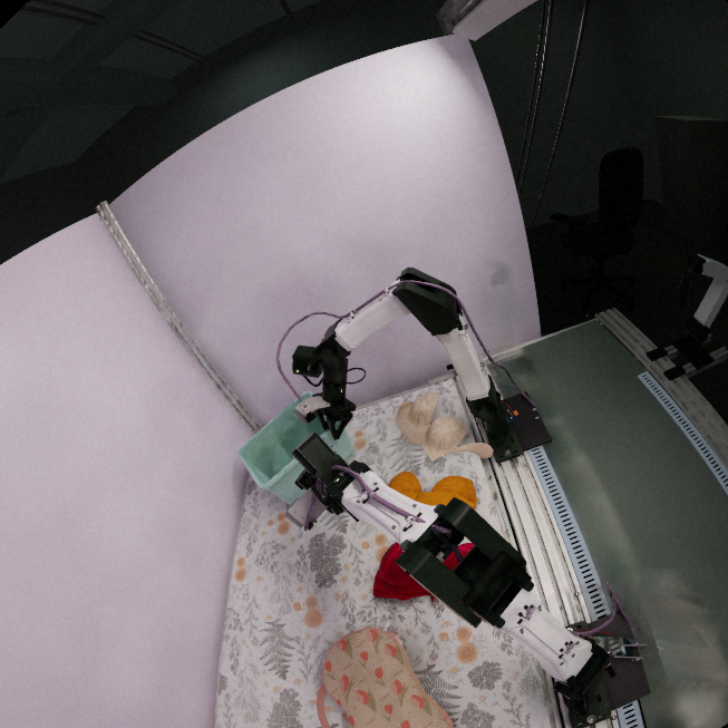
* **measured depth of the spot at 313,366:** 32 in
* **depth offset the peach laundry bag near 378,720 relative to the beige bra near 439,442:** -19 in
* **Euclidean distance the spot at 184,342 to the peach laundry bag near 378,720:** 42 in
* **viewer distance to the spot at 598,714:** 11 in
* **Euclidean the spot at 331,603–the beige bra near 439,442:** 19 in
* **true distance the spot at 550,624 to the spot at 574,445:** 20 in
